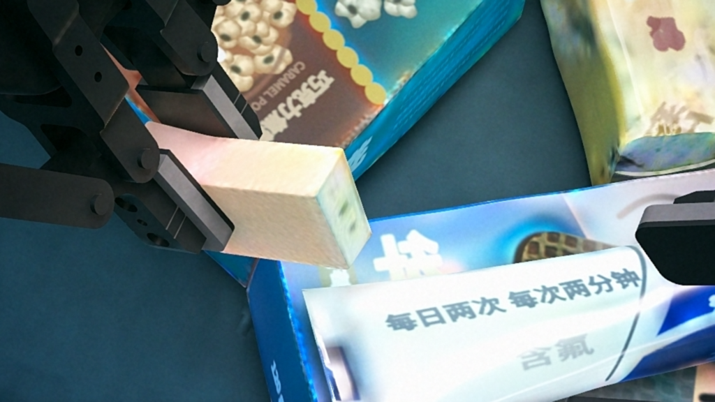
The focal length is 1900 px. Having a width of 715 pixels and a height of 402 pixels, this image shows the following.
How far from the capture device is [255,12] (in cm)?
66.7

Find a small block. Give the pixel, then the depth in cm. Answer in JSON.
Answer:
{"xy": [310, 191], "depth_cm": 46.1}

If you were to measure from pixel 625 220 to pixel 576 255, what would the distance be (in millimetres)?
38

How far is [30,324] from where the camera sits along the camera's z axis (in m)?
0.654

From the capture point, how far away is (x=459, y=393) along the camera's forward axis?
1.947ft

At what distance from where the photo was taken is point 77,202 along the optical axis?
0.444m

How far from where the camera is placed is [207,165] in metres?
0.485

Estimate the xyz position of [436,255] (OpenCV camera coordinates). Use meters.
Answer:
(0.026, 0.018, 0.633)

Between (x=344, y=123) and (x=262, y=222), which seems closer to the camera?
(x=262, y=222)

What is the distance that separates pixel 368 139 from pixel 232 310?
7.7 cm

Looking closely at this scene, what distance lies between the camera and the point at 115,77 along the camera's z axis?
44.4 centimetres

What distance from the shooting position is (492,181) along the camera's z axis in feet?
2.329

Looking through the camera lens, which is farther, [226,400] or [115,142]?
[226,400]

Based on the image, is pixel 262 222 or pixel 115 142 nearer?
pixel 115 142

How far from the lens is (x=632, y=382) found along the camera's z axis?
0.623 metres

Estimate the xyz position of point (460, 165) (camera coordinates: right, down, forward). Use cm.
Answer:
(3.8, -1.3, 71.1)

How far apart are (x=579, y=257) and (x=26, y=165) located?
204 mm

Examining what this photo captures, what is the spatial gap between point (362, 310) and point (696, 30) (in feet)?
0.592
